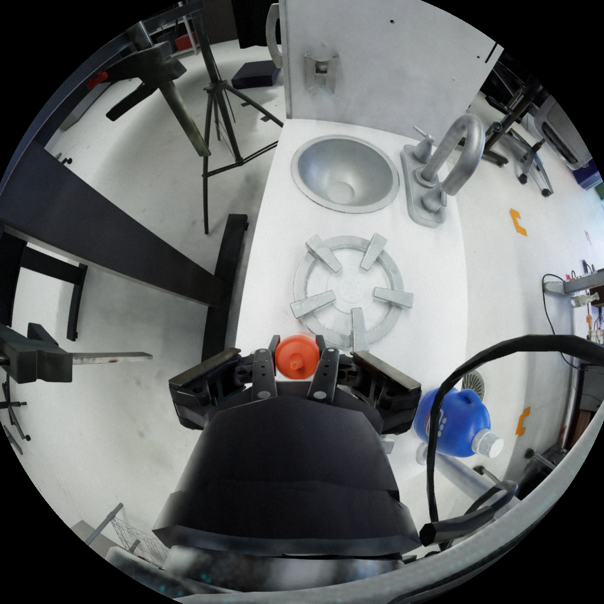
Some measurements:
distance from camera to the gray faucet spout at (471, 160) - 5.2 inches
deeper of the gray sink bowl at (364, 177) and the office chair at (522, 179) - The office chair
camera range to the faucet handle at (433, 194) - 9.1 inches
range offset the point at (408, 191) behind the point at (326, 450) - 8.9 inches
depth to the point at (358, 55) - 6.5 inches
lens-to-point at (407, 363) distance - 9.6 inches
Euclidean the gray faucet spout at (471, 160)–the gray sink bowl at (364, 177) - 8.9 inches
